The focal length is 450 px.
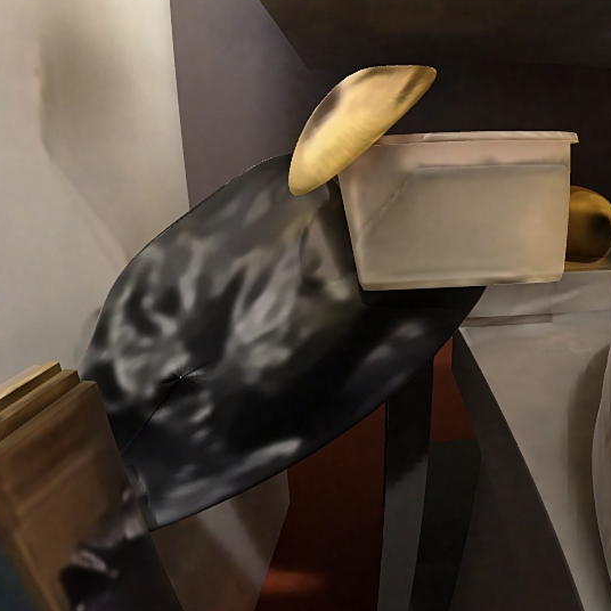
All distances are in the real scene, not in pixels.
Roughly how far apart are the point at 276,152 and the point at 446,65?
0.258 metres

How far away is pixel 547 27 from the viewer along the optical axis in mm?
345

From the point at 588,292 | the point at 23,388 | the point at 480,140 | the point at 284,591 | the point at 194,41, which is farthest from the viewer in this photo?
the point at 284,591

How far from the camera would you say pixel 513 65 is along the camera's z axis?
1.628 feet

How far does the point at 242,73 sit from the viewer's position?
554 millimetres

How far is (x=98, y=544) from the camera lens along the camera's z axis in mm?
270

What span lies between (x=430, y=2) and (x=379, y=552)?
114.8 cm

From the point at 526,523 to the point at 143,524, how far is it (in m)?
0.304

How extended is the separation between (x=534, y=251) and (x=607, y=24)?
11.00 inches

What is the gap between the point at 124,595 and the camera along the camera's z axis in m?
0.285

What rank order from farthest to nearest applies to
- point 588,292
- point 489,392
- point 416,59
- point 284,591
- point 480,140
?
1. point 284,591
2. point 416,59
3. point 588,292
4. point 480,140
5. point 489,392

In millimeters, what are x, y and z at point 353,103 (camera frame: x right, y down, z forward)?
(28, -111, 231)

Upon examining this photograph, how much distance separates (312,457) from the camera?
4.875 ft

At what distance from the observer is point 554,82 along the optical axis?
49.2cm

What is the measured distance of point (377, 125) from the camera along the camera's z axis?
0.765 ft

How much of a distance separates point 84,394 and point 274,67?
0.477 meters

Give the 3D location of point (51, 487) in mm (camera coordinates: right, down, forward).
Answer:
(-156, 117, 236)

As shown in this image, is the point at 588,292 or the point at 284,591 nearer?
the point at 588,292

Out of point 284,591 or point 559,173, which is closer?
point 559,173

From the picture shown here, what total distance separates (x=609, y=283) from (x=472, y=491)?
795 mm

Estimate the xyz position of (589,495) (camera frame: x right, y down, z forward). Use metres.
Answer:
(0.099, 0.066, 0.126)

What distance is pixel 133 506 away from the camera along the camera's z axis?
1.057ft

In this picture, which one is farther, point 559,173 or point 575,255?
point 575,255
